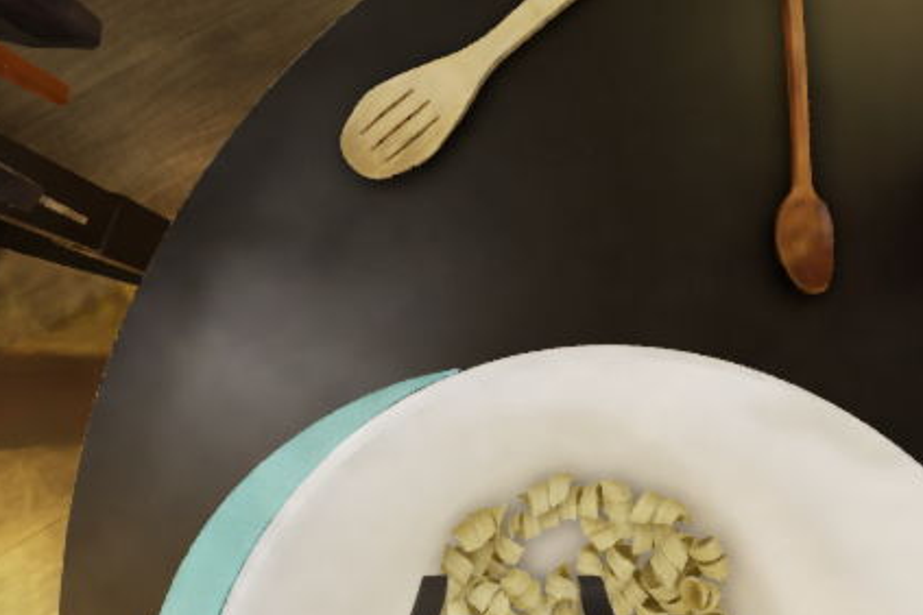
What's the distance from my viewpoint to pixel (68, 22) (cm)? Just the number. -> 33
Along the gripper's pointing direction, would the brown wooden spoon near (806, 221) lie beyond a 9 cm advance? -> yes
How far would my fingertips travel in a straight line to get to the slotted wooden utensil near (448, 97) (cm)? Just the number. -> 32
the 3d offset from hand to pixel (36, 197) in hand frame
I need it in cm. Just the number. Positive means right and down and forward. -> (-28, -15, +18)
Pixel (747, 29): how far in front of the fingers, along the direction the hand points (cm)? Just the number. -> 24
